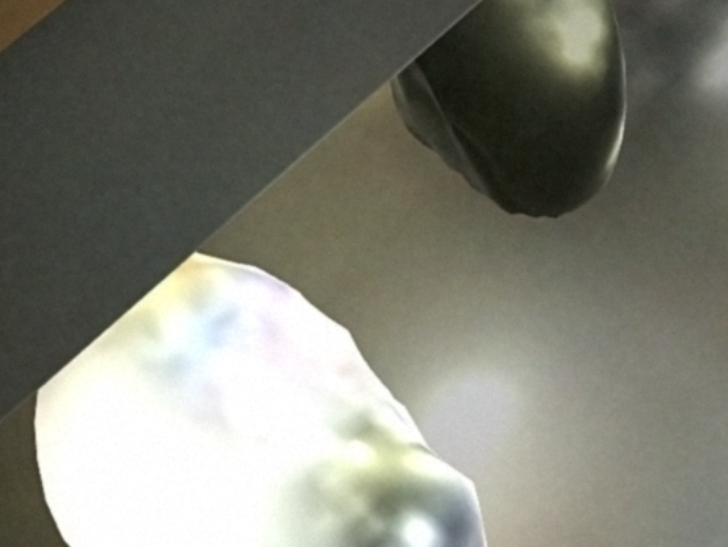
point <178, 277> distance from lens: 15.3 inches
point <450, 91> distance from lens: 17.6 inches
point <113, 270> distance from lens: 12.5 inches
